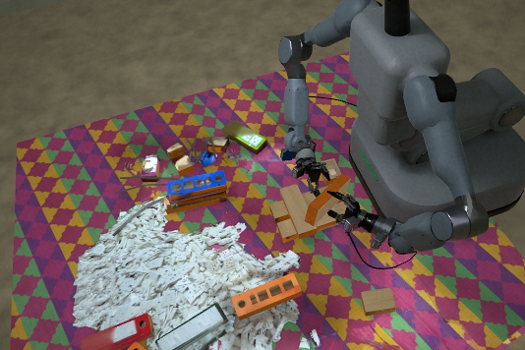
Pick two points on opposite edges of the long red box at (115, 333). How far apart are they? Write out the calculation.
Actual size ≈ 8.4 cm
Endpoints: (112, 326), (121, 348)
Size in pixels = √((121 − 112)² + (348 − 326)²) = 24 px
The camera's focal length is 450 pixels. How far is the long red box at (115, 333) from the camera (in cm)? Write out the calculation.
Distance from the camera = focal length × actual size ÷ size in pixels = 450 × 8.4 ÷ 24 = 157.5 cm
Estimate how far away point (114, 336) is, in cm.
156.3
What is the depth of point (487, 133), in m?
1.721
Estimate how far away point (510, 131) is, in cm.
172.8
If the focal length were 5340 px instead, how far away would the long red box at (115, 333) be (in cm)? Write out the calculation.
Distance from the camera = focal length × actual size ÷ size in pixels = 5340 × 8.4 ÷ 24 = 1869.0 cm
